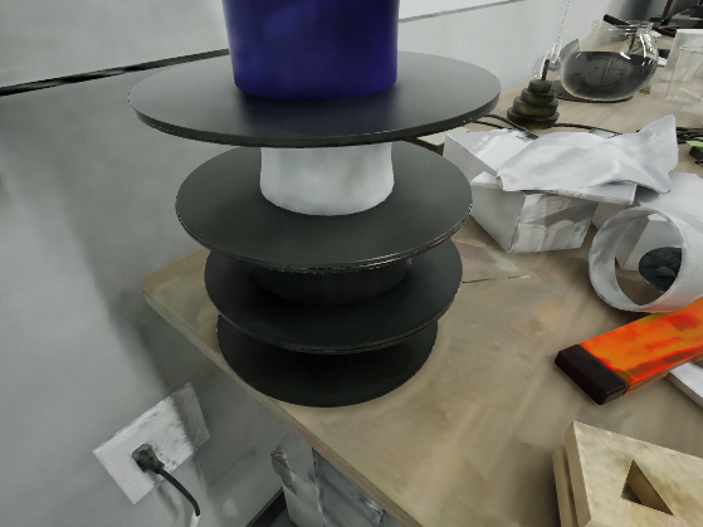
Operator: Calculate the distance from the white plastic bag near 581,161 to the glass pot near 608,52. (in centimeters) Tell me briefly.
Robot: 61.6 cm or so.
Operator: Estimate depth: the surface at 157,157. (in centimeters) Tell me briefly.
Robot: Its depth is about 38.2 cm.
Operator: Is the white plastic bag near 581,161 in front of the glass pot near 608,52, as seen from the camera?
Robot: yes
